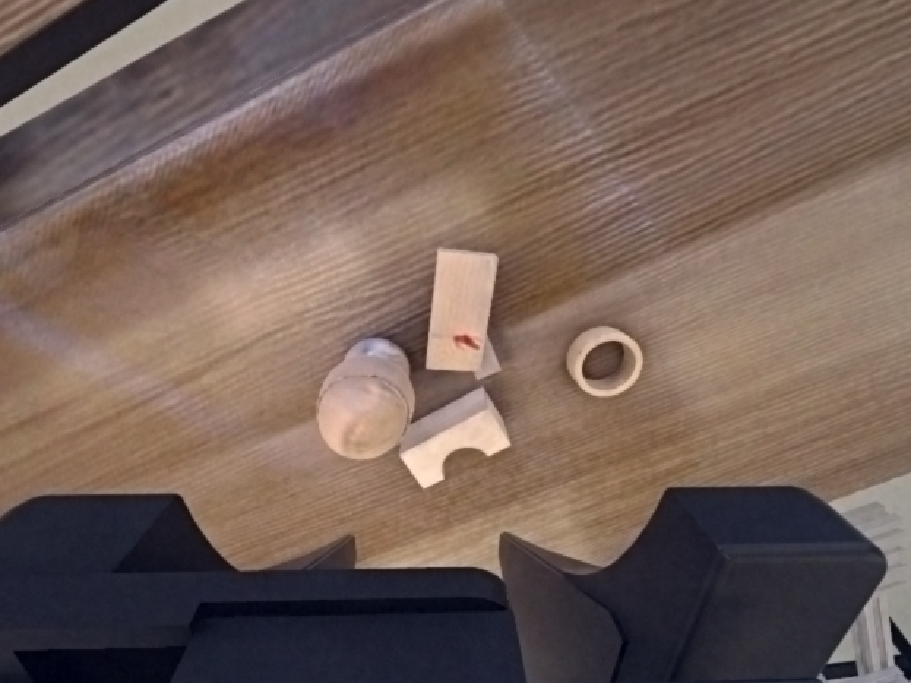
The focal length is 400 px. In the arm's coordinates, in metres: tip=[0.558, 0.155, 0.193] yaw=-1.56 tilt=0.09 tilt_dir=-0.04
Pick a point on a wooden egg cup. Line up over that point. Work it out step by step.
Wooden egg cup: at (370, 351)
Where the gripper would land: (426, 396)
Gap right in the picture: about -0.034 m
Gap up in the picture: about 0.035 m
Picture right, in the arm's axes = (cos(yaw), sin(yaw)) = (cos(-1.56), sin(-1.56)) = (0.011, -1.000)
Picture up, in the arm's axes = (-sin(yaw), cos(yaw)) = (1.000, 0.011)
Move = gap right * picture right + gap up * picture up = -0.034 * (0.011, -1.000) + 0.035 * (1.000, 0.011) = (0.035, 0.034) m
Target = tip + move = (0.558, 0.155) + (0.035, 0.034) = (0.593, 0.189) m
Length of the move = sqrt(0.035^2 + 0.034^2) = 0.049 m
Lined up already (within 0.02 m)? 0.049 >= 0.02, so no
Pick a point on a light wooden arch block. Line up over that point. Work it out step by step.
Light wooden arch block: at (427, 452)
Where the gripper would land: (426, 396)
Gap right in the picture: about 0.001 m
Gap up in the picture: about -0.022 m
Picture right, in the arm's axes = (cos(yaw), sin(yaw)) = (cos(-1.56), sin(-1.56)) = (0.011, -1.000)
Picture up, in the arm's axes = (-sin(yaw), cos(yaw)) = (1.000, 0.011)
Move = gap right * picture right + gap up * picture up = 0.001 * (0.011, -1.000) + (-0.022) * (1.000, 0.011) = (-0.022, -0.001) m
Target = tip + move = (0.558, 0.155) + (-0.022, -0.001) = (0.536, 0.154) m
Length of the move = sqrt((-0.022)^2 + (-0.001)^2) = 0.022 m
Lined up already (within 0.02 m)? 0.022 >= 0.02, so no
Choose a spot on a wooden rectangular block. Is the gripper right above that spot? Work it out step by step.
Wooden rectangular block: at (448, 331)
Where the gripper would land: (426, 396)
Gap right in the picture: about 0.011 m
Gap up in the picture: about 0.059 m
Picture right, in the arm's axes = (cos(yaw), sin(yaw)) = (cos(-1.56), sin(-1.56)) = (0.011, -1.000)
Picture up, in the arm's axes = (-sin(yaw), cos(yaw)) = (1.000, 0.011)
Move = gap right * picture right + gap up * picture up = 0.011 * (0.011, -1.000) + 0.059 * (1.000, 0.011) = (0.059, -0.010) m
Target = tip + move = (0.558, 0.155) + (0.059, -0.010) = (0.617, 0.145) m
Length of the move = sqrt(0.059^2 + (-0.010)^2) = 0.060 m
Lined up (within 0.02 m)? 0.060 >= 0.02, so no
